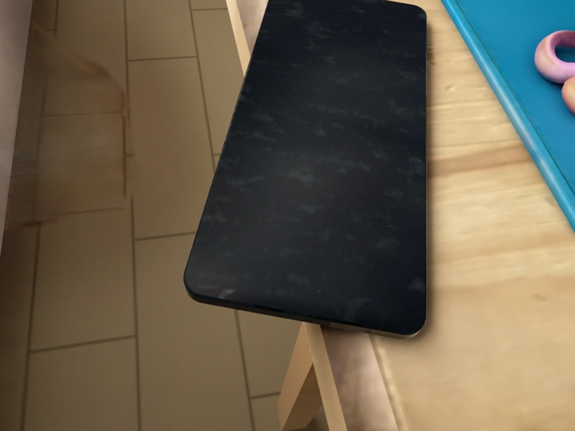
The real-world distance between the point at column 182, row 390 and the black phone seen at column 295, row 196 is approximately 85.5 centimeters.
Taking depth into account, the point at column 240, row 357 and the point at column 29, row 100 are 90.8 centimeters apart.
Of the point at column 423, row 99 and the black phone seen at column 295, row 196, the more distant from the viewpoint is the point at column 423, row 99.
